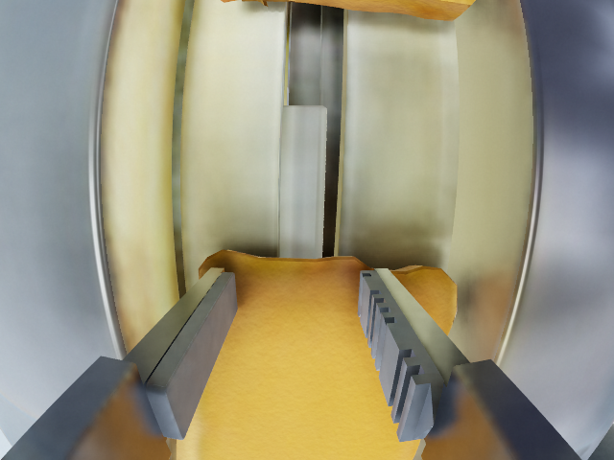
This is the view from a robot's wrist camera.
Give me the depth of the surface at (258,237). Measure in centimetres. Around 9.0 centimetres.
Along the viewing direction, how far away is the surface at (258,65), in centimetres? The depth is 8.0 centimetres.
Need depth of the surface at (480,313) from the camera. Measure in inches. Roughly 2.8 inches from the viewpoint.
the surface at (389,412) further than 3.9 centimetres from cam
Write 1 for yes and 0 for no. 1
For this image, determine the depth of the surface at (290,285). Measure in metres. 0.077 metres, roughly.
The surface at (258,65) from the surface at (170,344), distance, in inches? About 3.0 inches, straight-line.
